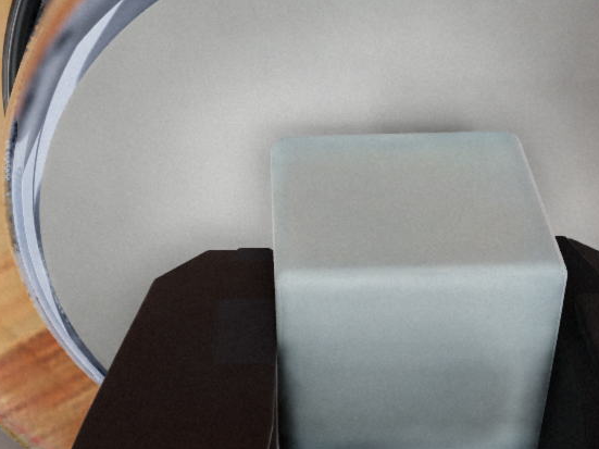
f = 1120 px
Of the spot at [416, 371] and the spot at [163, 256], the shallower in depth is the spot at [416, 371].
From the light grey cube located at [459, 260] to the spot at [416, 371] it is 0.5 inches.
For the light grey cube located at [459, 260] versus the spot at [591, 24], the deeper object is the spot at [591, 24].
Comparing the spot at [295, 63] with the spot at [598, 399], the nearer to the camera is the spot at [598, 399].
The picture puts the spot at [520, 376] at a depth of 4.0 inches.
